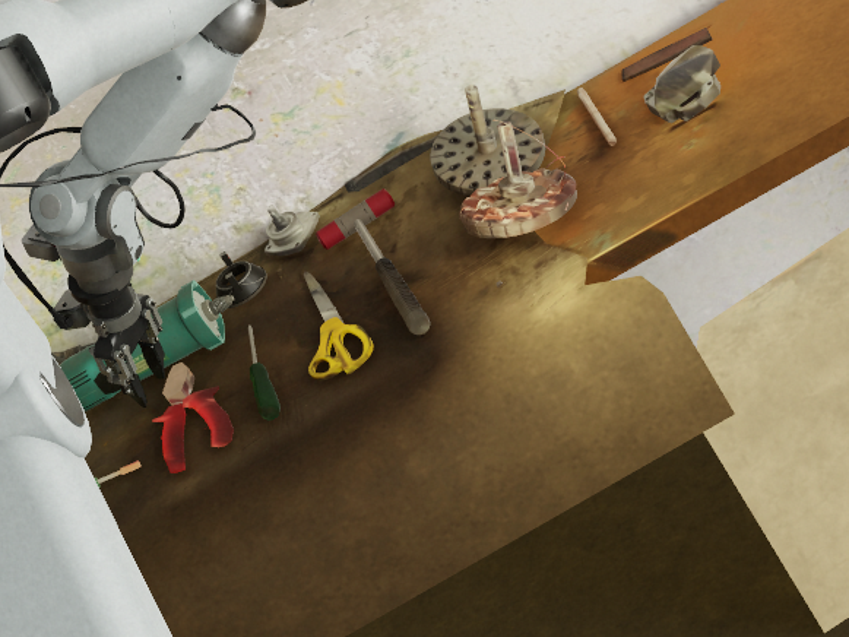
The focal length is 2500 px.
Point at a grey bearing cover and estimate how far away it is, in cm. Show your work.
Pixel: (294, 231)
Edges: (266, 229), (314, 231)
Apparent size = √((314 - 266)² + (231 - 229)²) = 48 px
Real size ≈ 6.0 cm
Distance = focal length × real size / apparent size = 2500 × 6.0 / 48 = 312.5 cm
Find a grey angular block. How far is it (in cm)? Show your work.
Pixel: (693, 94)
Edges: (657, 115), (715, 57)
Apparent size = √((715 - 657)² + (115 - 57)²) = 82 px
Real size ≈ 9.7 cm
Distance = focal length × real size / apparent size = 2500 × 9.7 / 82 = 295.7 cm
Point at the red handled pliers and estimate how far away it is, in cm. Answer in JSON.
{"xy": [200, 399], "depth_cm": 287.1}
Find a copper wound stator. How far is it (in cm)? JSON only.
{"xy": [494, 218], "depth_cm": 276.2}
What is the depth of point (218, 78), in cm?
252.2
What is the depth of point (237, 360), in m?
2.913
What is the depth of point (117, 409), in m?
2.957
